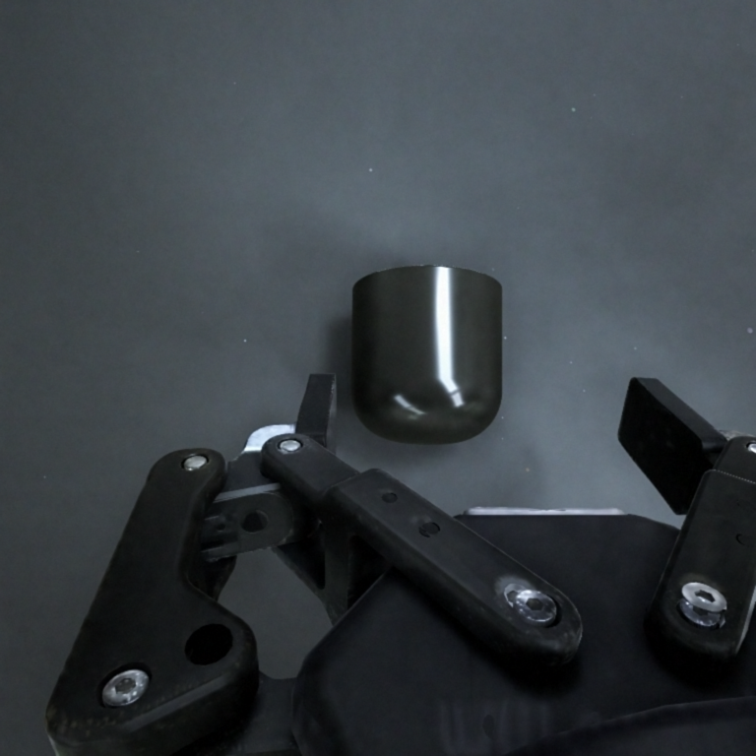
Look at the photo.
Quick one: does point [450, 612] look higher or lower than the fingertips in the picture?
lower
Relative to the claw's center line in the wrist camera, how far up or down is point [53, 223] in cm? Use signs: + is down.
-3.9
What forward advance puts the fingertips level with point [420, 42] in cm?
12.3
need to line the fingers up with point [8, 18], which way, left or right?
left
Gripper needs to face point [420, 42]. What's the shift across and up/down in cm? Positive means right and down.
[-0.9, -10.7]
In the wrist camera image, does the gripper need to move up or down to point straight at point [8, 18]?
up
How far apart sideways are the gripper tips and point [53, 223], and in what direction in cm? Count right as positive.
-15.5
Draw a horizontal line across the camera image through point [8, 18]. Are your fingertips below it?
yes
